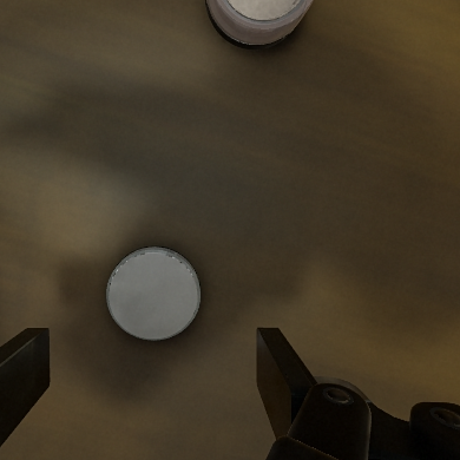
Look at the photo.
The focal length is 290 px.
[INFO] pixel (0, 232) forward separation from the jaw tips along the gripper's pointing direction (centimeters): 6.5
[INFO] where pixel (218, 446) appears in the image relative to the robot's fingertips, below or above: below
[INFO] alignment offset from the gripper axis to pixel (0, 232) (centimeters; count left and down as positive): (10.5, -3.8)
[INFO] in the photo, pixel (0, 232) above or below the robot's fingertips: above
